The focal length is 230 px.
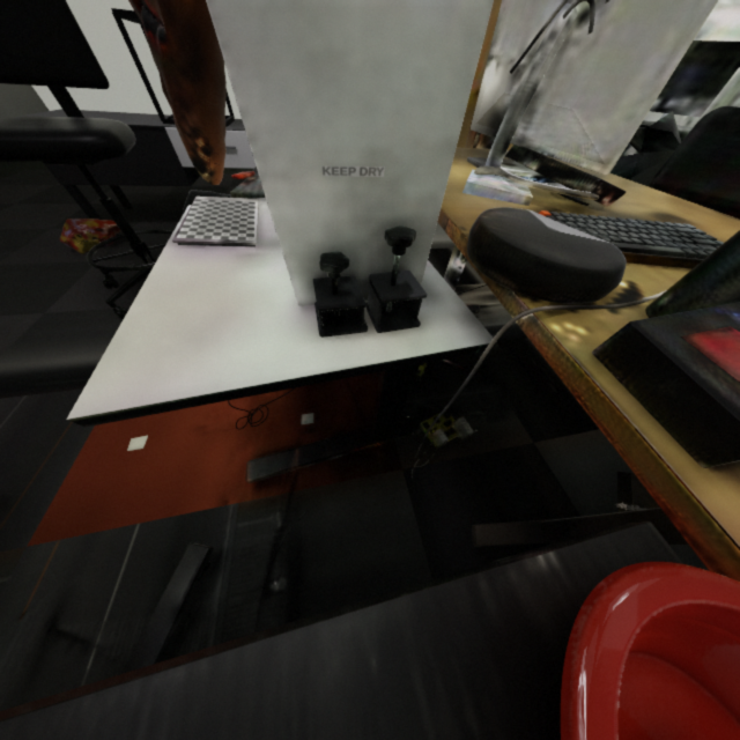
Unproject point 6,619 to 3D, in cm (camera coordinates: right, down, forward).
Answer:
(-95.1, 65.1, 59.1)

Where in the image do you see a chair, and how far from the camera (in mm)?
(38, 135), 826 mm

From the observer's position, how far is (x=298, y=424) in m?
0.96

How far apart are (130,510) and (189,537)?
0.763 ft

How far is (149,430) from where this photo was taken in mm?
909

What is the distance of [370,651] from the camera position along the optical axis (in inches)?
4.90

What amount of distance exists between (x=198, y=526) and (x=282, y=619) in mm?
379

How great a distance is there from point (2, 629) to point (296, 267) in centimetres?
118.9

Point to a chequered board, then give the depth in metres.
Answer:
(227, 223), 0.634 metres

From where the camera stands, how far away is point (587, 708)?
0.09 metres

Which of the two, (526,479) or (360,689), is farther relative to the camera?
(526,479)

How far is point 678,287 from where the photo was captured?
26.0 cm

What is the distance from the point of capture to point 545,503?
82.9cm

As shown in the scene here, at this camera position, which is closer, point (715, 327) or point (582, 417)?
point (715, 327)

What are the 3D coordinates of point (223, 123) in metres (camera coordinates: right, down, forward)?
(-0.284, -0.479, 0.438)

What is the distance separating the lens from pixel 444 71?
0.24 meters

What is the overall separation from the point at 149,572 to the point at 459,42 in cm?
125.4

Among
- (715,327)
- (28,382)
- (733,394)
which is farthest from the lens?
(28,382)

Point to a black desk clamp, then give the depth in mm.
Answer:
(330, 304), 361 mm

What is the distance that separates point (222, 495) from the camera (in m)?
0.79
